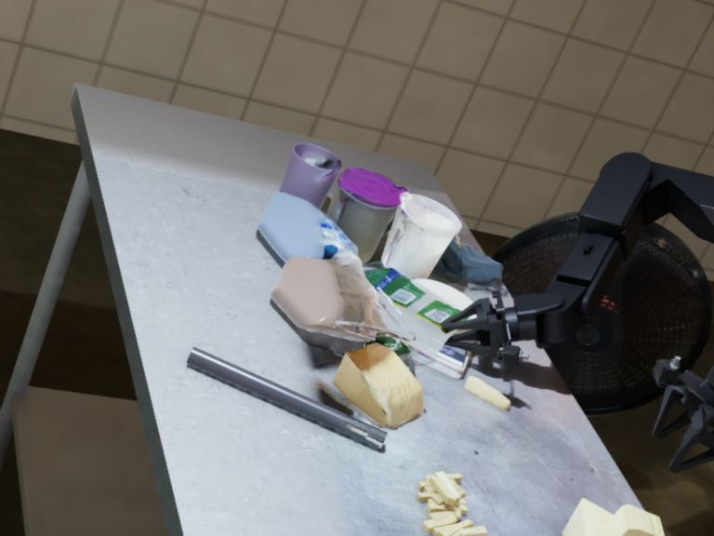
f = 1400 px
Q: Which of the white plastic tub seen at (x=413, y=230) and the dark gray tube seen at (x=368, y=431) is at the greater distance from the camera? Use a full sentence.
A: Comparing the white plastic tub seen at (x=413, y=230) with the dark gray tube seen at (x=368, y=431), the object at greater depth is the white plastic tub.
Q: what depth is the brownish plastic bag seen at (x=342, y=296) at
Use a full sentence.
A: The brownish plastic bag seen at (x=342, y=296) has a depth from the camera of 2.18 m.
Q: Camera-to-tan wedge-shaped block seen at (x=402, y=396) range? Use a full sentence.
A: The scene depth at the tan wedge-shaped block seen at (x=402, y=396) is 2.06 m.
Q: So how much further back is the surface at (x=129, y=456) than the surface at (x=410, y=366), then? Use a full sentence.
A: The extra depth of the surface at (x=129, y=456) over the surface at (x=410, y=366) is 0.64 m.
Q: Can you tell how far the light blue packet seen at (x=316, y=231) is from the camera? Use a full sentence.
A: The light blue packet seen at (x=316, y=231) lies at roughly 2.34 m from the camera.
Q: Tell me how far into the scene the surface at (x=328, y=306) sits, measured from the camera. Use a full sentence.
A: From the lens, the surface at (x=328, y=306) is about 2.15 m away.
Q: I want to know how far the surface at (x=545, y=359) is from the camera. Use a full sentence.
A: The photo places the surface at (x=545, y=359) at a depth of 2.40 m.
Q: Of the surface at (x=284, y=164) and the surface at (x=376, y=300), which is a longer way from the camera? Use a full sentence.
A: Of the two, the surface at (x=284, y=164) and the surface at (x=376, y=300), the farther is the surface at (x=284, y=164).
